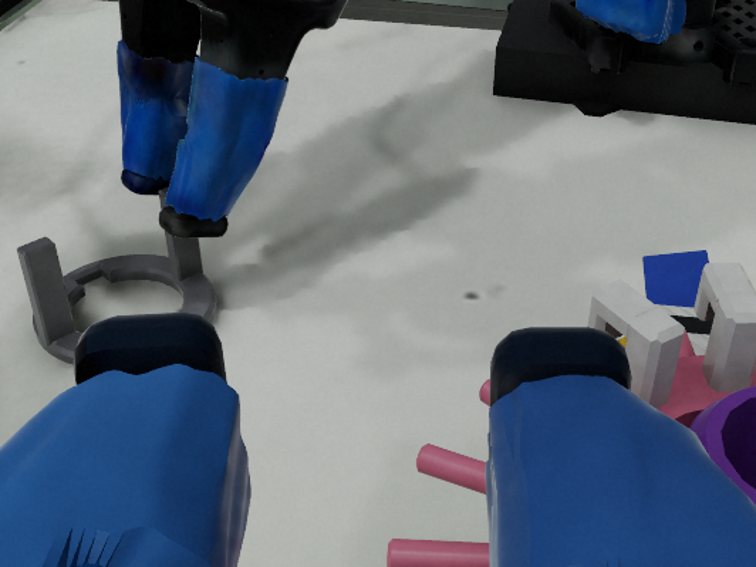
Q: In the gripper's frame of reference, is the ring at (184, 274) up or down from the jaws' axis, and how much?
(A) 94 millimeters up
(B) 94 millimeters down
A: B
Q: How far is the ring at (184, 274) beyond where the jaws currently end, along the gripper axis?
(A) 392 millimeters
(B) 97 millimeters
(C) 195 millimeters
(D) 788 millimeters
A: C
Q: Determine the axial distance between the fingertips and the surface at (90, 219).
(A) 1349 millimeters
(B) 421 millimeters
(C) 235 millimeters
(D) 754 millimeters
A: C
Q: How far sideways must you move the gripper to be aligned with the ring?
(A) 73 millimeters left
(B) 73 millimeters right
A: A
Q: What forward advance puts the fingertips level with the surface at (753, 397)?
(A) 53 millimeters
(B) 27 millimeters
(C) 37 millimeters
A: A
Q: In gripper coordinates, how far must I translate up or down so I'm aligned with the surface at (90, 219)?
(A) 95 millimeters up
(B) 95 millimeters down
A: B
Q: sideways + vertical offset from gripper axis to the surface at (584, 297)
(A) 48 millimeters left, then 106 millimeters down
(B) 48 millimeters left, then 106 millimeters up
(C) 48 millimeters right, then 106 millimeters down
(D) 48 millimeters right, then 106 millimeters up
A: C
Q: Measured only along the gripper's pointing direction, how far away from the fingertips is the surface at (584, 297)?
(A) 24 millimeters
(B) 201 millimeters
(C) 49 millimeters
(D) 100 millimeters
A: B
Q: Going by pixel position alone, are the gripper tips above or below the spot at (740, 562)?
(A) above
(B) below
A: A
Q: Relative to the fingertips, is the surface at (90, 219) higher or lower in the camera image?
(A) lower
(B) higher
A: B
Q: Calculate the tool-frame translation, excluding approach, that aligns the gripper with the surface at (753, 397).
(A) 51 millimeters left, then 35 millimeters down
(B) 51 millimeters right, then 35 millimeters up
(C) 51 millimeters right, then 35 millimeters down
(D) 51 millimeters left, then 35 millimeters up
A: C
